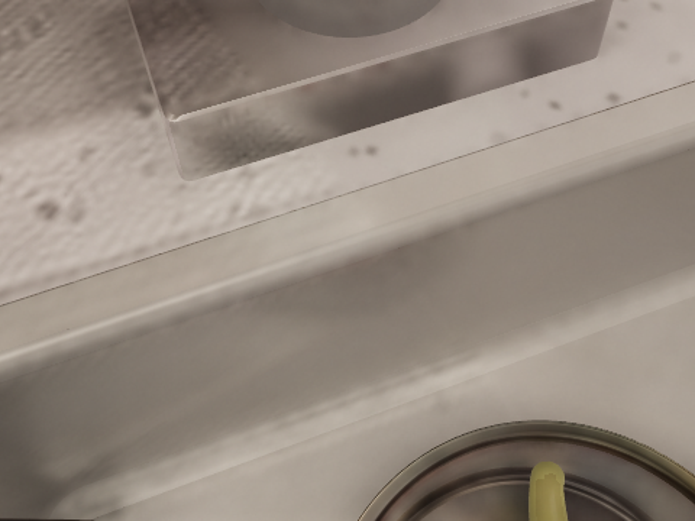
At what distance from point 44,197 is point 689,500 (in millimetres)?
148

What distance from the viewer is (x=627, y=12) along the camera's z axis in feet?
0.57

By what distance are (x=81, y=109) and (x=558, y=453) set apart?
130 mm

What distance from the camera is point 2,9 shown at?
0.18m

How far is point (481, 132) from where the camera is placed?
160mm

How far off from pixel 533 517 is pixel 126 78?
126 millimetres

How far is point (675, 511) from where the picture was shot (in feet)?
0.57

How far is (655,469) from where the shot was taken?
6.59 inches

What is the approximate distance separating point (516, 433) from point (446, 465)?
1.7cm

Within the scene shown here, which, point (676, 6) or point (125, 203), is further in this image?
point (676, 6)

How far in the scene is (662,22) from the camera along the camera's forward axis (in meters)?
0.17

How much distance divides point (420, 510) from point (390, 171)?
0.283ft

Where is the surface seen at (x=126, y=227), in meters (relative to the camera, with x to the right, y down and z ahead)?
(-0.043, -0.006, 0.151)

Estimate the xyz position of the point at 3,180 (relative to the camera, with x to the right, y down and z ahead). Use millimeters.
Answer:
(-69, -16, 157)

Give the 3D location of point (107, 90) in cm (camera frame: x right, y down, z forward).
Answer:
(-5.1, -3.6, 16.6)

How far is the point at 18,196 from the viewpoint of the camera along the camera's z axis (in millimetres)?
155

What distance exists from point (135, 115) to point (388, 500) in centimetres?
9.6

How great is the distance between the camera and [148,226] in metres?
0.15

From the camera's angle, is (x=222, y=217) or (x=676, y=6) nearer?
(x=222, y=217)

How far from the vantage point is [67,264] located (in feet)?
0.48

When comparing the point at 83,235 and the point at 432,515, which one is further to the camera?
the point at 432,515
